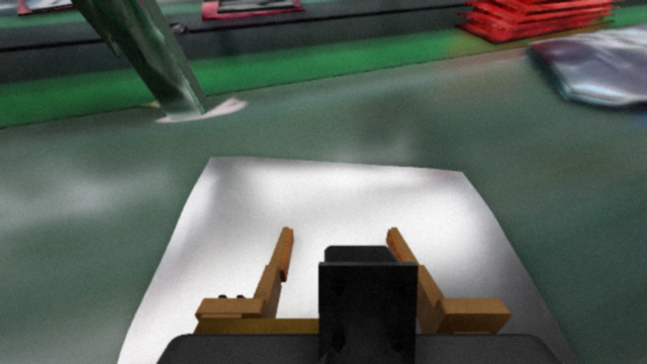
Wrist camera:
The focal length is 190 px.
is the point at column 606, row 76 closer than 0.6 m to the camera Yes
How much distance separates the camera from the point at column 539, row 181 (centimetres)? 19.1 cm
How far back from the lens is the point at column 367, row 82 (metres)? 0.308 m
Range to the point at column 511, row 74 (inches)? 12.7 in
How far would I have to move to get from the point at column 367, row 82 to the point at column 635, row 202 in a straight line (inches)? 12.3 in
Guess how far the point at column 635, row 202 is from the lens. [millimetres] 177 mm
